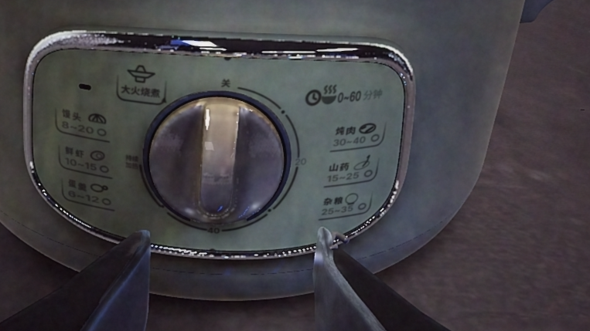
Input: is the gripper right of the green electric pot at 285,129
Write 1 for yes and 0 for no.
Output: 0
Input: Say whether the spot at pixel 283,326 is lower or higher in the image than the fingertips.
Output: Lower
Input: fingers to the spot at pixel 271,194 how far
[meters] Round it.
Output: Roughly 0.04 m
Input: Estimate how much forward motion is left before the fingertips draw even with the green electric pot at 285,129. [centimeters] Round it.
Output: Roughly 5 cm
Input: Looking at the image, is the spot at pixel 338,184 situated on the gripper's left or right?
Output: Right
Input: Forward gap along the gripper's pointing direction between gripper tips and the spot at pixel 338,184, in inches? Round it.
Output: Roughly 2 in
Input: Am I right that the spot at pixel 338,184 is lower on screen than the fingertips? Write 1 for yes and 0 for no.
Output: 0
